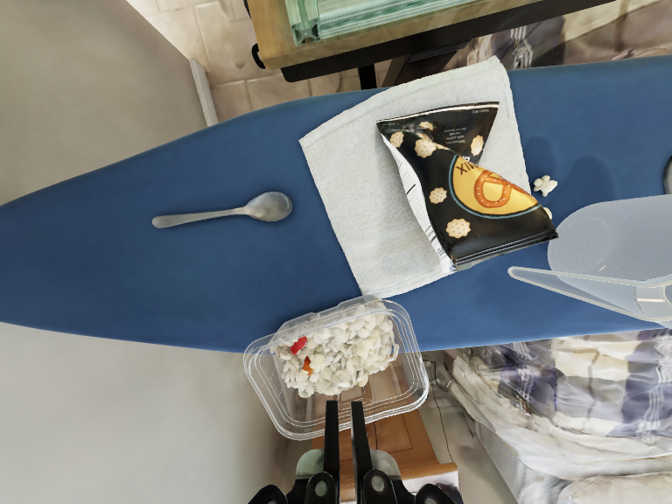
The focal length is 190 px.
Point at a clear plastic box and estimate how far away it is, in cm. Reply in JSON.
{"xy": [383, 398], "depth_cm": 23.0}
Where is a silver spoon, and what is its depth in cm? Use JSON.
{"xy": [267, 210], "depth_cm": 23.8}
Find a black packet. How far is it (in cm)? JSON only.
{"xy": [469, 220], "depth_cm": 15.9}
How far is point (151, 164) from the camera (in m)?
0.23
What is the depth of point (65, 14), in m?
0.45
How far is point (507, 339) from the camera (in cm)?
28.3
